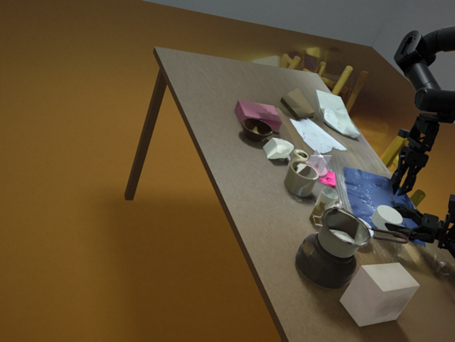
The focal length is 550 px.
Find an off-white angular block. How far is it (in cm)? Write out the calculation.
Location: (282, 147)
Endpoints: (268, 158), (286, 140)
Size in pixels = √((286 - 268)² + (158 - 140)²) = 25 px
Actual size ≈ 9.1 cm
Distance = focal length · actual size / size in pixels = 550 · 9.1 / 25 = 200.2 cm
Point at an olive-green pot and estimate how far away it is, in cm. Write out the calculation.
Location: (305, 176)
Endpoints: (287, 171), (314, 184)
Size in pixels = √((314 - 287)² + (184 - 171)²) = 30 px
Actual size ≈ 9.8 cm
Distance = focal length · actual size / size in pixels = 550 · 9.8 / 30 = 179.7 cm
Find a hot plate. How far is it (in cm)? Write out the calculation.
Location: (329, 264)
Endpoints: (299, 248), (351, 278)
Size in pixels = √((351 - 299)² + (278 - 248)²) = 60 px
Actual size ≈ 15.6 cm
Distance = focal length · actual size / size in pixels = 550 · 15.6 / 60 = 143.0 cm
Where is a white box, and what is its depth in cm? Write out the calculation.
Location: (389, 283)
Endpoints: (356, 323), (399, 263)
Size in pixels = √((399 - 356)² + (323 - 263)²) = 74 px
Actual size ≈ 19.0 cm
Distance = focal length · actual size / size in pixels = 550 · 19.0 / 74 = 141.2 cm
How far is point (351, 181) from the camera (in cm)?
194.7
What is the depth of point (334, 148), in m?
2.11
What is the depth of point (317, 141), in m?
2.11
